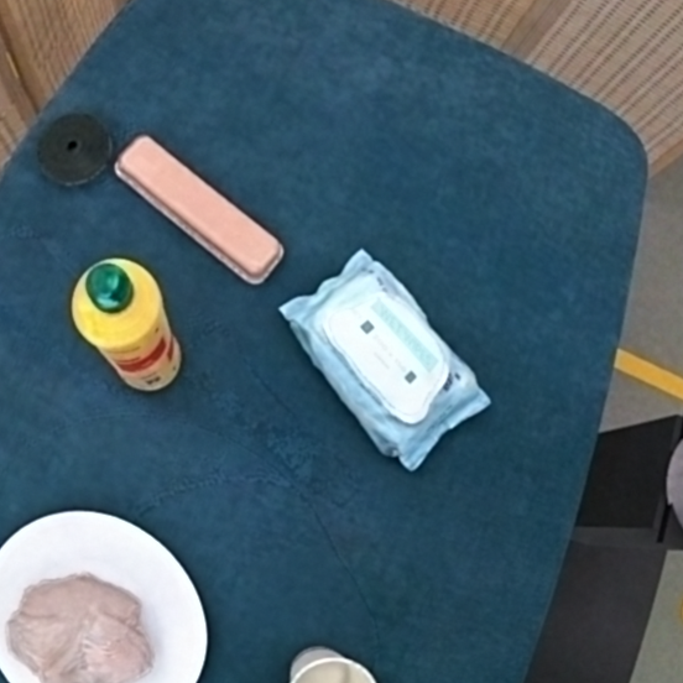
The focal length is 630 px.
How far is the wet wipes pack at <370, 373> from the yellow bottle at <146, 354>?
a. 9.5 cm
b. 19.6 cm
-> b. 19.6 cm
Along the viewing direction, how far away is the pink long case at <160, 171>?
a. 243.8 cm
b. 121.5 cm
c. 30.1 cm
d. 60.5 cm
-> d. 60.5 cm
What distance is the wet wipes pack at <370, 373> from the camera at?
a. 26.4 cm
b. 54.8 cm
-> b. 54.8 cm
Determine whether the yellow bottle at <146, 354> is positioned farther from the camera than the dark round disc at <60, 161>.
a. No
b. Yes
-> a. No
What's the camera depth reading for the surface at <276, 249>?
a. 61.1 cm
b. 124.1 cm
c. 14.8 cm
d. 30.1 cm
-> a. 61.1 cm
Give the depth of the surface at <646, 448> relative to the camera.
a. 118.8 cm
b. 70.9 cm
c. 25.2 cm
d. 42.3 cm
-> b. 70.9 cm
